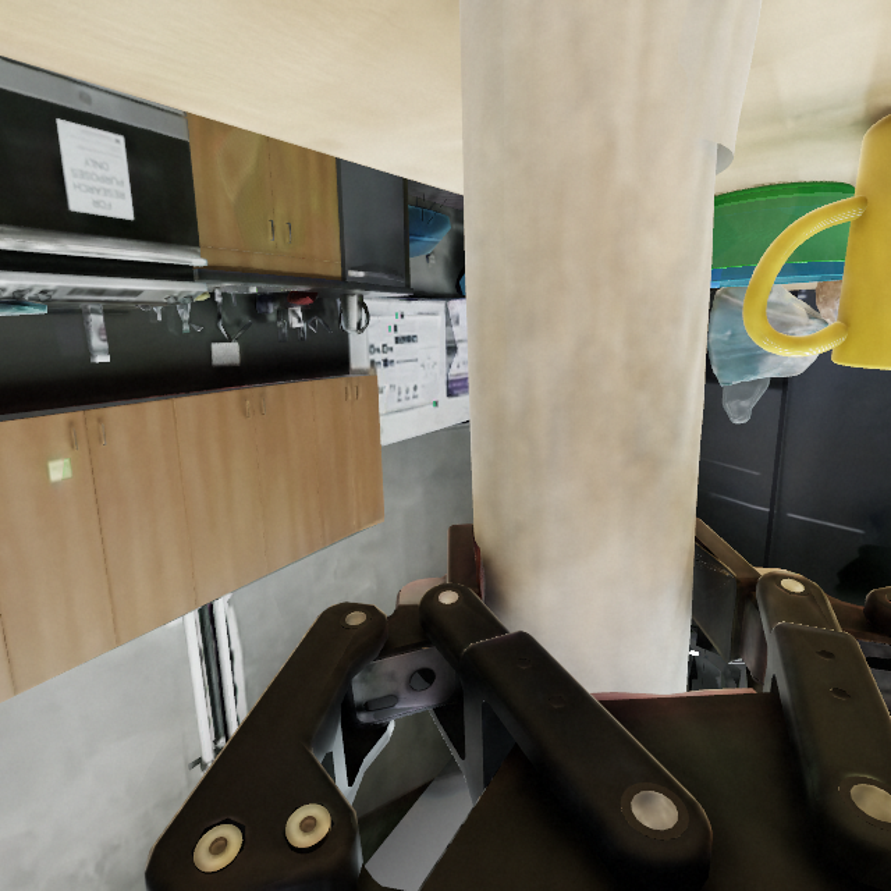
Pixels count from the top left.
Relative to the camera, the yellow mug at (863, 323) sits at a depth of 9.3 in.
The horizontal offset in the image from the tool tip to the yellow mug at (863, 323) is 5.5 in right.
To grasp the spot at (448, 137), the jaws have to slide left.
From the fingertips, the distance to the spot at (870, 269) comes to 7.3 in.
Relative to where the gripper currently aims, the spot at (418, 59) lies 1.7 in left and 5.4 in up.
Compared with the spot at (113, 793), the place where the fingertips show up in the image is higher.
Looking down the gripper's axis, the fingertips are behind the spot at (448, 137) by 4.4 in.
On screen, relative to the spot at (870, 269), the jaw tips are lower.
